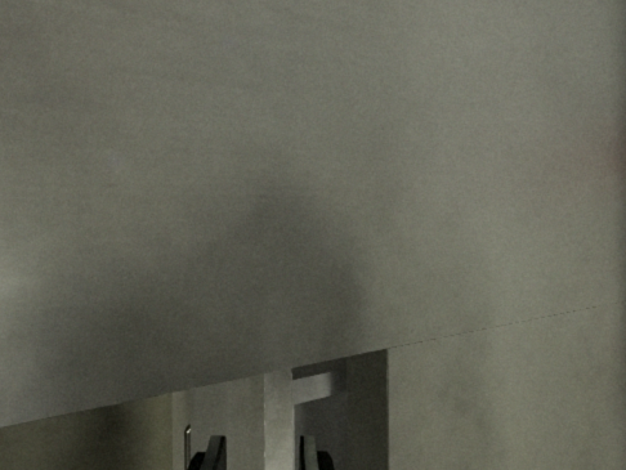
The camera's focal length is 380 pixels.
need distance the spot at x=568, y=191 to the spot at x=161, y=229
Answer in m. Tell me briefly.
My estimate is 0.266 meters.

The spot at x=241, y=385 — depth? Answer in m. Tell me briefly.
Its depth is about 0.241 meters.

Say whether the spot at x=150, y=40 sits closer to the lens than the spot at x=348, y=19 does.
Yes

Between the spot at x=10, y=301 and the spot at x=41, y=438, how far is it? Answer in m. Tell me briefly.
I'd say 1.042 meters.

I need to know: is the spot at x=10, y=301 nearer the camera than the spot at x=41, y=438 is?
Yes

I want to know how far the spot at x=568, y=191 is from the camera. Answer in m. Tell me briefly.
0.274 meters or so.

